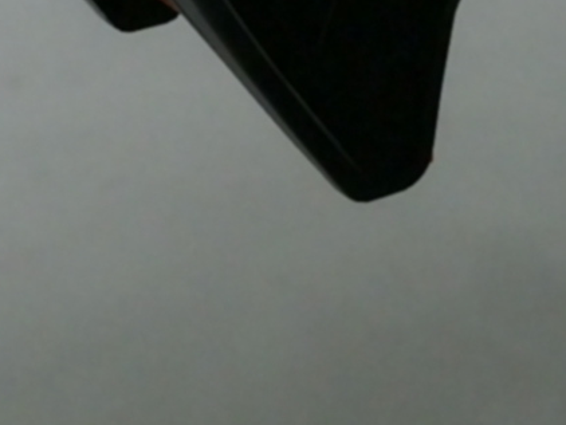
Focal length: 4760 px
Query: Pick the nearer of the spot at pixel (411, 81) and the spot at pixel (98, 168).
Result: The spot at pixel (411, 81).
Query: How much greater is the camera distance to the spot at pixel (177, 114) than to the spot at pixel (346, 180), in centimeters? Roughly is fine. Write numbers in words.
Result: Sixteen centimetres.
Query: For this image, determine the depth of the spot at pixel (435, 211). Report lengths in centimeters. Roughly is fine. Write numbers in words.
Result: Eighty-two centimetres.
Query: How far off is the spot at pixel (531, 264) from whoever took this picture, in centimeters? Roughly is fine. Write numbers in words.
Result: Eighty-two centimetres.
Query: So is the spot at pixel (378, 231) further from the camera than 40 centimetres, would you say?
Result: Yes.
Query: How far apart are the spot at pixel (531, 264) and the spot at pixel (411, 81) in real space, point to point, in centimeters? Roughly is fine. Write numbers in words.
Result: Sixteen centimetres.
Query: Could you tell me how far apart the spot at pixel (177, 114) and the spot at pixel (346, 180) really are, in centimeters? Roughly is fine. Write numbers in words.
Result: Sixteen centimetres.
